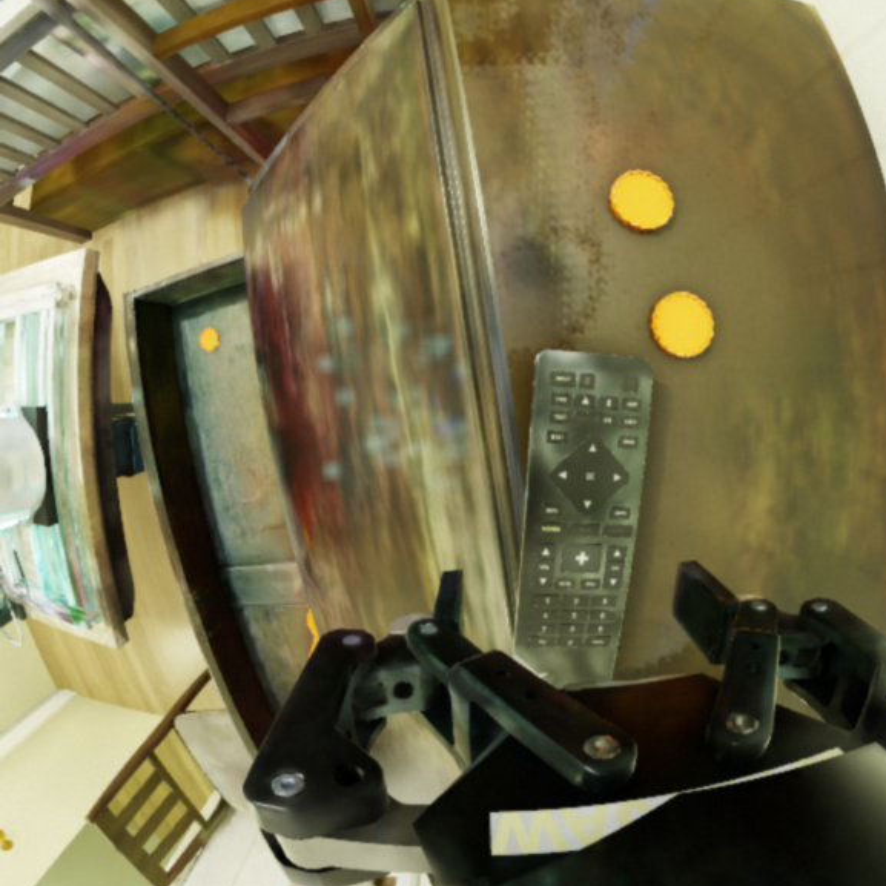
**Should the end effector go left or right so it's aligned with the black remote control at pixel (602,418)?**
right

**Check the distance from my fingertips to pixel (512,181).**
about 184 mm

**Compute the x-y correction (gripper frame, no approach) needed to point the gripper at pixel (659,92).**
right by 64 mm and up by 235 mm

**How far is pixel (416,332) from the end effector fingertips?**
about 153 mm

